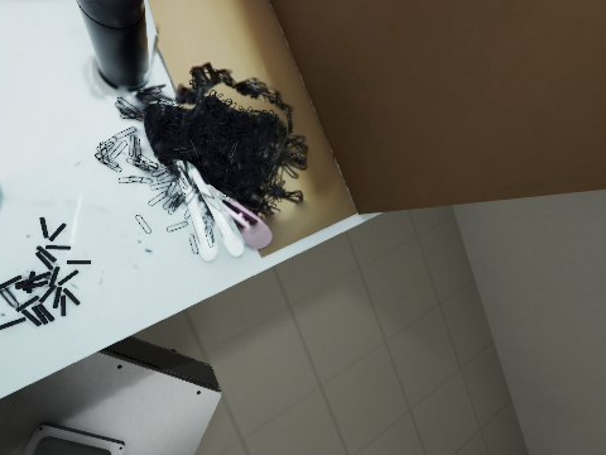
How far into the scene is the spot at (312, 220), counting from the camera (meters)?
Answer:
0.482
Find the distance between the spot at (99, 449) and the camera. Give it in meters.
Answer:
0.591
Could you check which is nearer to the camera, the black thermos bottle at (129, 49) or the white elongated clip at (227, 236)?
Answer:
black thermos bottle
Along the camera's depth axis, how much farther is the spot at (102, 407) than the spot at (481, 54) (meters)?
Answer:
0.335
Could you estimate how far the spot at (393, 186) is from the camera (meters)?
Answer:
0.428
